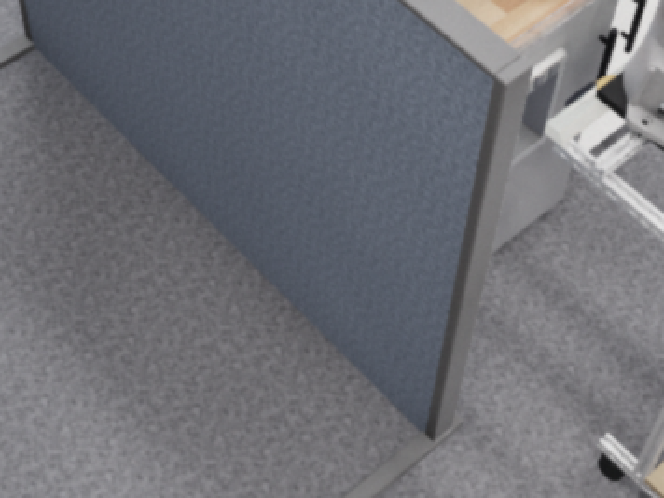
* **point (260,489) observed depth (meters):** 2.1
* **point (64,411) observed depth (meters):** 2.2
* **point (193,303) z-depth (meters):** 2.3
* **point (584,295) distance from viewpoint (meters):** 2.3
